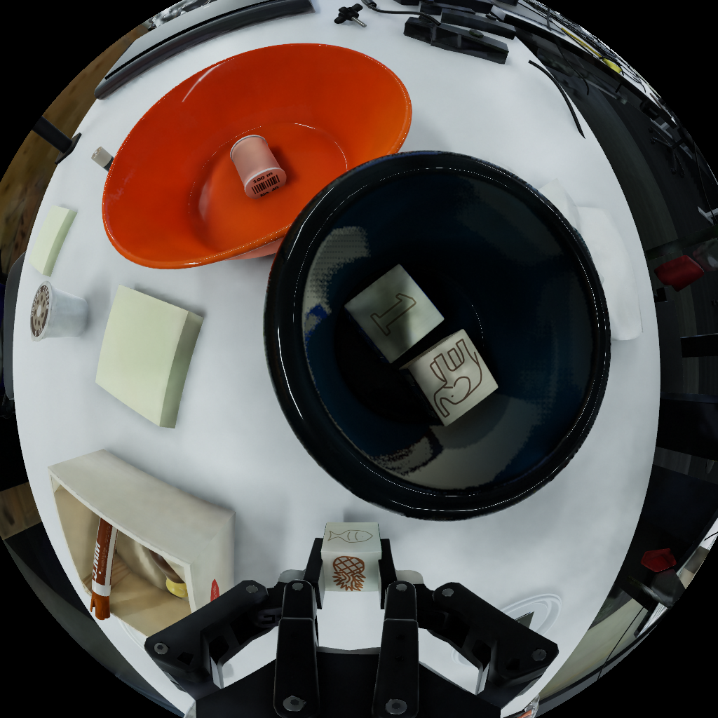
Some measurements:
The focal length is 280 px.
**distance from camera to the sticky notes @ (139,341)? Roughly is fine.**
0.14 metres

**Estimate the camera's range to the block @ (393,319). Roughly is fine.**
0.11 metres

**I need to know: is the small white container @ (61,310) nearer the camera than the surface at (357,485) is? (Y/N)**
N

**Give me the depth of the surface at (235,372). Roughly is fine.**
0.15 metres

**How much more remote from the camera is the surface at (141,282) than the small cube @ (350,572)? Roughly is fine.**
0.05 metres

